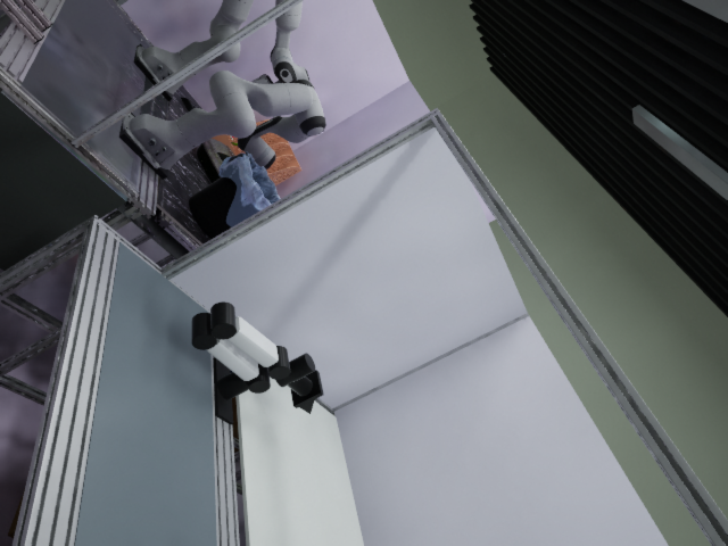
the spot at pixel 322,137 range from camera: 2.97m
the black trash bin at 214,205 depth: 1.92m
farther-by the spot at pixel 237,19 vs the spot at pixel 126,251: 0.70m
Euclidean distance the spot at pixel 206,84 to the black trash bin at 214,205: 1.05m
